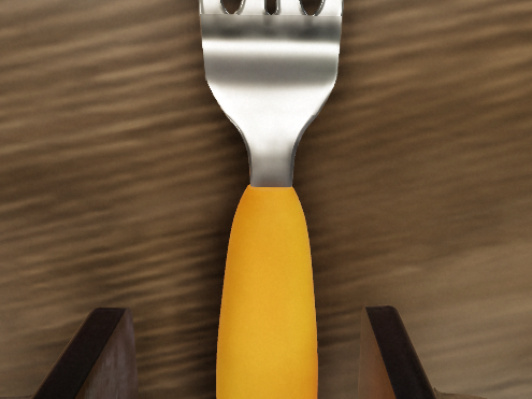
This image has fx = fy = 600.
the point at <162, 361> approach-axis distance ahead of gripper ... 1.2 cm
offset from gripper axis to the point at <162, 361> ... 1.9 cm to the left, 1.1 cm down
